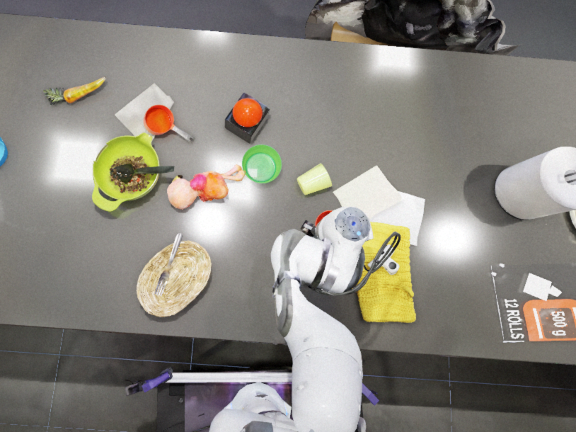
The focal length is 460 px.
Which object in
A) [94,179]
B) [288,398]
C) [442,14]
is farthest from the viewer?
[442,14]

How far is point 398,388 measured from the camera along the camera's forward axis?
226.4 centimetres

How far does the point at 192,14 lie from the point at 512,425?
2587 millimetres

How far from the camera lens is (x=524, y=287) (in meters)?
1.43

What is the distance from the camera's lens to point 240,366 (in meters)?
2.18

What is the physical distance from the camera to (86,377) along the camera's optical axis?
207.2 cm

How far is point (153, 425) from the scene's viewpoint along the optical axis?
208.6 cm

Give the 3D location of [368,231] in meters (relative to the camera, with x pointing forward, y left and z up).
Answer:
(0.928, -0.156, -0.029)

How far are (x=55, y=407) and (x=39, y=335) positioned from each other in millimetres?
322

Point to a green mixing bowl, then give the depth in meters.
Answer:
(151,159), 1.320 meters

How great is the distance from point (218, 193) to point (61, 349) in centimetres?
133.3

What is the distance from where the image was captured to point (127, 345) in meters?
2.12

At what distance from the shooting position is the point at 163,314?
1237 millimetres

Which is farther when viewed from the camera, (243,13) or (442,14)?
(243,13)

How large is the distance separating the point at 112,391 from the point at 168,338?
33.2 centimetres

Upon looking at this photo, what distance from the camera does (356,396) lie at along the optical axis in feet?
2.30

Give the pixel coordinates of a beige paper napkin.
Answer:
(368, 190)

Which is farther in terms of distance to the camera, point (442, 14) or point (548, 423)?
point (548, 423)

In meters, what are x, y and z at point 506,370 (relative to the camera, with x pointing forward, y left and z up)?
(2.348, -1.016, -0.716)
